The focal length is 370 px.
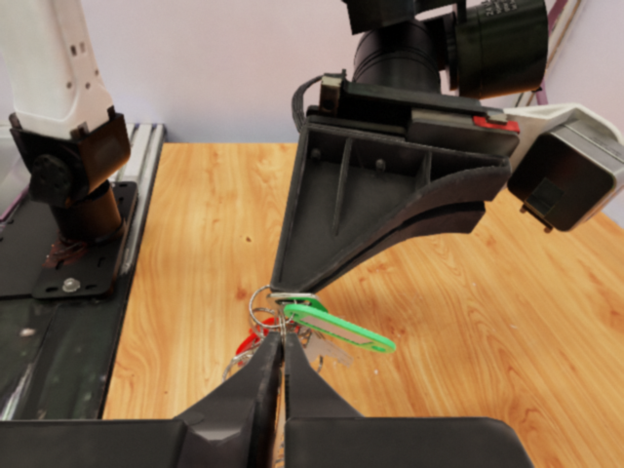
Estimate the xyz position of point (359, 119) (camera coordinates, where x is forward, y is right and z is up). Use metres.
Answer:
(0.194, 0.025, 0.060)

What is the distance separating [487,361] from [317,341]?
259 mm

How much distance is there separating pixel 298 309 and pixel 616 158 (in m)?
0.160

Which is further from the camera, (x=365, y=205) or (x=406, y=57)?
(x=406, y=57)

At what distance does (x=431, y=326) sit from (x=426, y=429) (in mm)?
393

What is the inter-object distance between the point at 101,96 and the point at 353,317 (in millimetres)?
323

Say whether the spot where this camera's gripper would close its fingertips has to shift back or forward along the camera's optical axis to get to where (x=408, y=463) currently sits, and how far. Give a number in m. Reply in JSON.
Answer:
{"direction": "back", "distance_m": 0.108}

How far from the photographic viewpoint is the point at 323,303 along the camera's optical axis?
0.146 meters

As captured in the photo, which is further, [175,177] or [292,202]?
[175,177]

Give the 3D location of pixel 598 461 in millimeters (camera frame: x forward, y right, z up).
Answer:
(311, 241, -191)

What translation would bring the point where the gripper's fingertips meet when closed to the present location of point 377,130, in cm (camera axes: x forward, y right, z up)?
(3.6, 4.2, 8.4)

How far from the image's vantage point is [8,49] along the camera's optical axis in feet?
0.920

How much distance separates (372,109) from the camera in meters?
0.188

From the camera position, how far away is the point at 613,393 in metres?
0.360

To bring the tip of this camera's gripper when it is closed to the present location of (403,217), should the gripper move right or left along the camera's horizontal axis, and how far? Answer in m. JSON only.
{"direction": "right", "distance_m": 0.053}

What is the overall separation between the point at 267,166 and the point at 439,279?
12.75 inches

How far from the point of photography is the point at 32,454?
0.030 meters

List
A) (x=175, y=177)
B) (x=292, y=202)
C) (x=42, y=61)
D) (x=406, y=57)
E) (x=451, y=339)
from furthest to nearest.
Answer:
(x=175, y=177) → (x=451, y=339) → (x=42, y=61) → (x=406, y=57) → (x=292, y=202)

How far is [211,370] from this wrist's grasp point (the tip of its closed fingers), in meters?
0.232

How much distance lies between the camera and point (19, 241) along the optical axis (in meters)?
0.414

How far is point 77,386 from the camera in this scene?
1.022 feet

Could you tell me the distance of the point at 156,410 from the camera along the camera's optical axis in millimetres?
306

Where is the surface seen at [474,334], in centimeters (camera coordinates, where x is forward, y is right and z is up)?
(39.6, 17.4, -10.8)

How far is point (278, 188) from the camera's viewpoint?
56.4 cm

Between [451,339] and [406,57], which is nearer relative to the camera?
[406,57]

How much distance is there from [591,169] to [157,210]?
470mm

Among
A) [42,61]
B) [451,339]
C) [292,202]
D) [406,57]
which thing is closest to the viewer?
[292,202]
